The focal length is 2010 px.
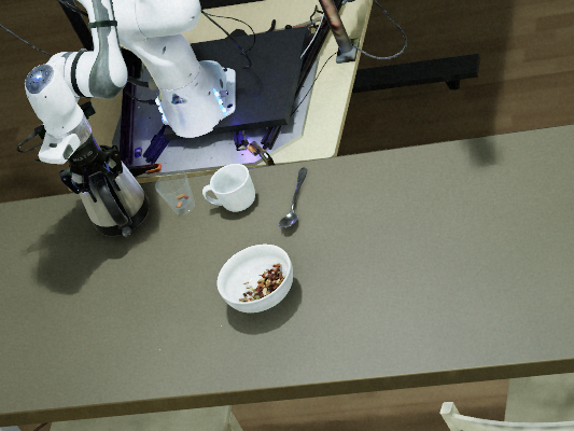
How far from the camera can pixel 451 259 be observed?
13.491ft

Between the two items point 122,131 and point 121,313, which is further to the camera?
point 122,131

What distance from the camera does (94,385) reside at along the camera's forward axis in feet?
13.831

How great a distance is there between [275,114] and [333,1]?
0.300m

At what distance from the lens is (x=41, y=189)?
20.346ft

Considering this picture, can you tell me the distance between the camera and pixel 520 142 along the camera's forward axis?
4.277 metres

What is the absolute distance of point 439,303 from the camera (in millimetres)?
4039

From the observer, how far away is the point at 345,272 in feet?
13.751

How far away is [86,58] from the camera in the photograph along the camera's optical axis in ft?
13.838

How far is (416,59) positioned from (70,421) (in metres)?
1.910

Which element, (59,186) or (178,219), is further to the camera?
(59,186)

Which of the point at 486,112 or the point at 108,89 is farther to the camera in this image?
the point at 486,112

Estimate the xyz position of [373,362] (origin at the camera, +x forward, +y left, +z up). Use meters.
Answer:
(3.992, -0.172, -0.293)

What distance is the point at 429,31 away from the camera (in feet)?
19.932

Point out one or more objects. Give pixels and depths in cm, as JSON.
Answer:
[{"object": "silver spoon", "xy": [291, 216], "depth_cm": 436.0}, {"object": "white bowl", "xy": [257, 258], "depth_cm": 424.8}, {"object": "white mug", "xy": [233, 180], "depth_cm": 445.7}, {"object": "clear cup", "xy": [183, 198], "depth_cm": 444.6}]

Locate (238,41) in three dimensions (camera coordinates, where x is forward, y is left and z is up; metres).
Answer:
(4.866, 0.118, 0.422)

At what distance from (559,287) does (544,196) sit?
0.258 metres

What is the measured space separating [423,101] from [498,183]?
1.674 meters
